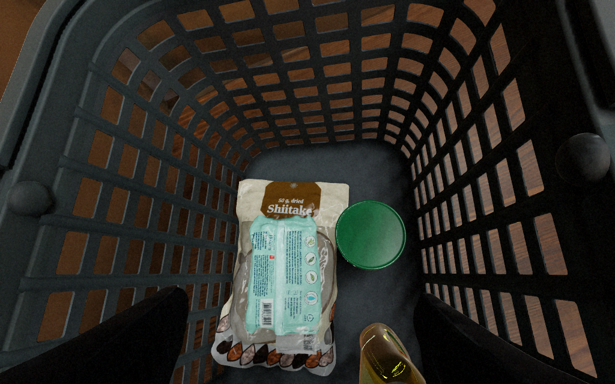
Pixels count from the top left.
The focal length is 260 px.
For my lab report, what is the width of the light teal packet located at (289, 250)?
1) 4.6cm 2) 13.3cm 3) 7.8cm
3) 7.8cm
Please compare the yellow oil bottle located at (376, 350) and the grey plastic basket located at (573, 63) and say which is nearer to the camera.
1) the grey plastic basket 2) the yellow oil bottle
1) the grey plastic basket
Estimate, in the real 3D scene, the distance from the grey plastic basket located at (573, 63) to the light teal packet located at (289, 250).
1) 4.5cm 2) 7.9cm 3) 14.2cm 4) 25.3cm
4) 25.3cm
